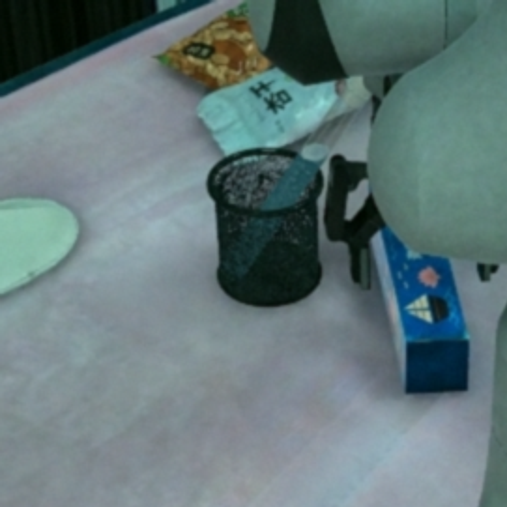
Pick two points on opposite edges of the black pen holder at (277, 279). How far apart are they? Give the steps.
Real size ≈ 12.6 cm
Edge pixels: (264, 148), (264, 306)
Apparent size = 306 - 148 = 158 px
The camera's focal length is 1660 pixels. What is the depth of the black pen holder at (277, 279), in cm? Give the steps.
Distance from the camera = focal length * real size / apparent size = 1660 * 12.6 / 158 = 132.4 cm
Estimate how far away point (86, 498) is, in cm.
115.9
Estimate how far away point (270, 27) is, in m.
1.002
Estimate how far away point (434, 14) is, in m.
1.006
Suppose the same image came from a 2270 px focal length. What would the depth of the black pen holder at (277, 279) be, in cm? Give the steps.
Distance from the camera = focal length * real size / apparent size = 2270 * 12.6 / 158 = 181.0 cm
